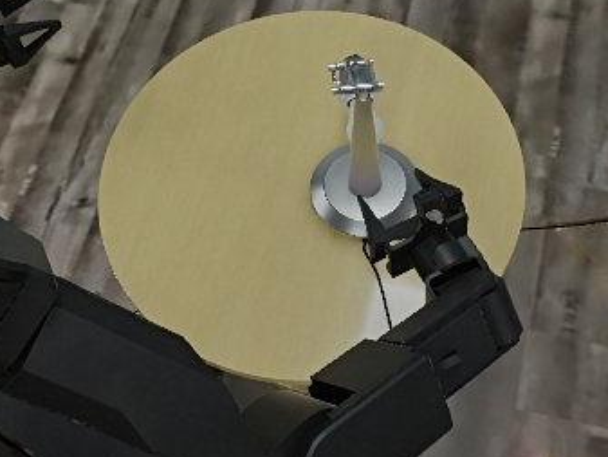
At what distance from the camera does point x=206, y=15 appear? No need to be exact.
2.4 meters.

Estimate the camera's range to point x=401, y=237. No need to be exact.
1.0 meters.

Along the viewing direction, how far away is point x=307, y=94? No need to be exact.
1.4 meters.

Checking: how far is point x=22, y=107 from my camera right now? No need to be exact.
2.3 meters.

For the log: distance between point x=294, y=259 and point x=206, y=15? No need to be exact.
1.3 meters.

